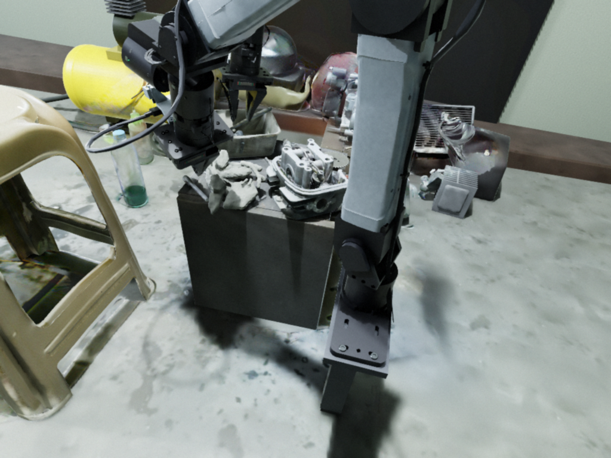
- I want to know how far the brown plastic stool at pixel (21, 349) is from the camera. I need it in millimeters.
- 602 mm
- I want to know how far the green liquid bottle at pixel (128, 173) is from the camera. I need it in millimeters.
- 1079 mm
- I want to know how far the crumpled rag at pixel (225, 184) is from the camera. I need it in millimeters.
- 684 mm
- I want to know how far the spot at (213, 309) is from the camera. I need it in millimeters.
- 901 mm
- I want to know how far the spot at (483, 31) is from the camera. I need it in millimeters.
- 1519 mm
- I want to know how far the spot at (549, 301) is from the camera. I need it in millimeters.
- 1022 mm
